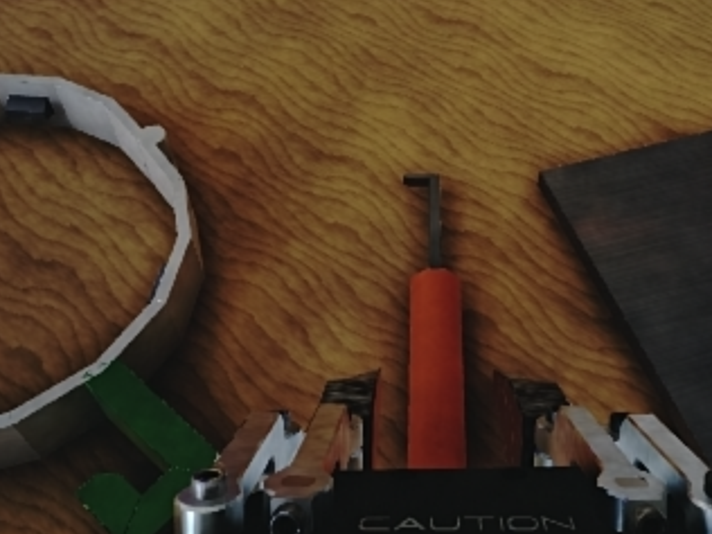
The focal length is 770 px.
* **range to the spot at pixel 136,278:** 289 millimeters
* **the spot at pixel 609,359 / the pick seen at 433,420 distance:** 70 millimeters
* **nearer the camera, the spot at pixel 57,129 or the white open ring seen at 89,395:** the white open ring seen at 89,395
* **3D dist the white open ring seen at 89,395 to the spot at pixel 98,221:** 85 millimeters
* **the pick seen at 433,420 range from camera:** 232 millimeters
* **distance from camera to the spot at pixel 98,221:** 306 millimeters
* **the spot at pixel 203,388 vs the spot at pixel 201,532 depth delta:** 146 millimeters
